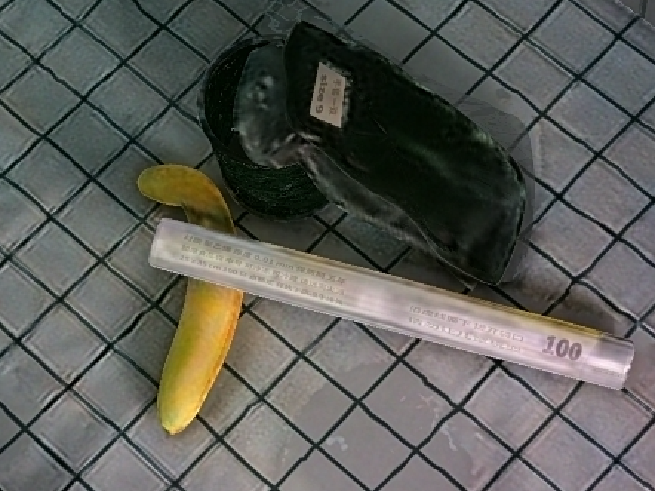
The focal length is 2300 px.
estimated 3D distance, the spot at (529, 487) to the yellow banana seen at (214, 313) ... 0.7 ft
lens-to-yellow banana seen at (214, 313) distance ... 4.7 ft
the spot at (479, 9) camera depth ... 5.1 ft
measured depth of the spot at (77, 70) ... 5.1 ft
the spot at (251, 410) distance from viewpoint ... 4.7 ft
depth of the spot at (20, 404) ... 4.8 ft
the spot at (202, 169) → the spot at (319, 442) length ... 0.7 ft
the spot at (529, 487) depth ... 4.6 ft
